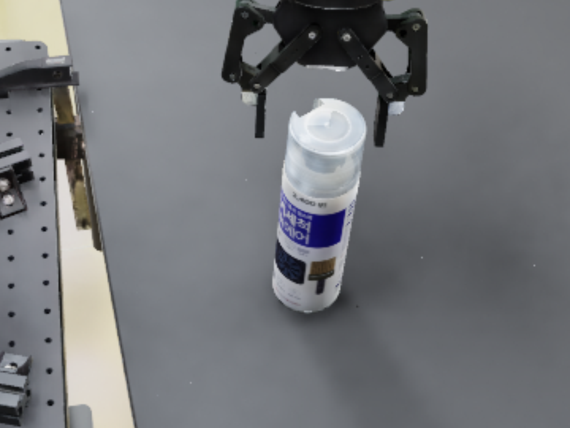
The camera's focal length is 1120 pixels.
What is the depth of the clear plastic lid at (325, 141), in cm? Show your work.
True span: about 7.6 cm
Edges: (319, 198), (330, 98)
Span in pixels = sqrt((330 - 319)^2 + (198 - 98)^2) = 101 px
Distance = focal length * true span / span in pixels = 1120 * 7.6 / 101 = 84.3 cm
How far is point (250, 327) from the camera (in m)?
0.982
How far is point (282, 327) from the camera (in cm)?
98.3
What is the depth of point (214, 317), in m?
0.986
